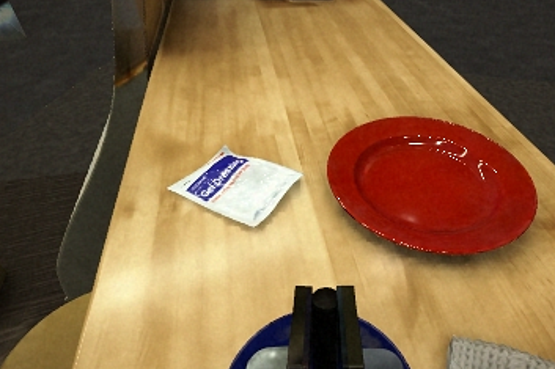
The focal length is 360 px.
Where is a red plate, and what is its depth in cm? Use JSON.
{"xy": [415, 156], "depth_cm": 52.3}
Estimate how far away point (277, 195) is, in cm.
44.5
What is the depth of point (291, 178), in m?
0.465
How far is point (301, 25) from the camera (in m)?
0.898
